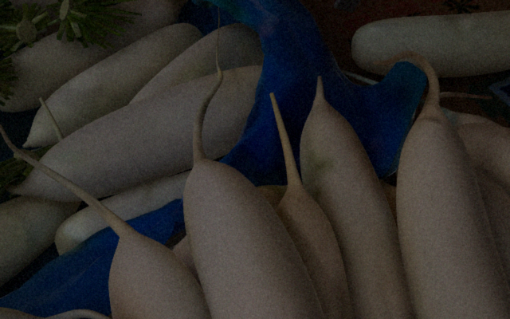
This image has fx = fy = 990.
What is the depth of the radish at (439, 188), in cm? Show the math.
Real span ≈ 5.9 cm
Edge pixels: (396, 199), (476, 180)
Span in the image = √((476 - 396)² + (199 - 180)²) = 82 px
Distance from the camera = focal length × real span / span in the image = 990 × 5.9 / 82 = 71.2 cm
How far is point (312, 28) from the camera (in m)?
0.964
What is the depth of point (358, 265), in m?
0.700
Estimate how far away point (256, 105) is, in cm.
84.9
